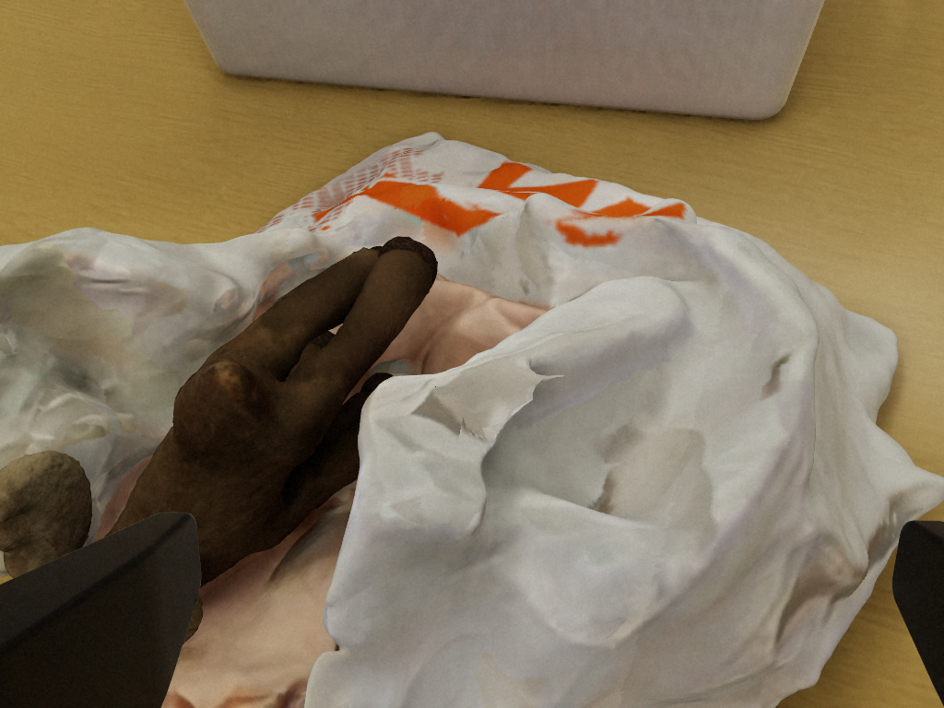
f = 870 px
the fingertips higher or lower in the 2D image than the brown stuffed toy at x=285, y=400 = lower
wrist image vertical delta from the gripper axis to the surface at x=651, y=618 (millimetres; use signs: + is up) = -94
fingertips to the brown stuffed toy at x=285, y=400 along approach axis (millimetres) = 197
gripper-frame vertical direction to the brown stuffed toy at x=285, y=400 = down
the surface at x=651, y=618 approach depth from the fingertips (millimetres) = 127
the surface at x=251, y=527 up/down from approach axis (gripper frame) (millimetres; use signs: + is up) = -101
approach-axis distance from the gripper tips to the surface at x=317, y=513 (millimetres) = 242
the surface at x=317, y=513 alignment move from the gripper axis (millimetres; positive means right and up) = [-77, -121]
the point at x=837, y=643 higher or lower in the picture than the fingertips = lower
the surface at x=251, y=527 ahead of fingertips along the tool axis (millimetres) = 194
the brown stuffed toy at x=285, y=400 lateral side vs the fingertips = left
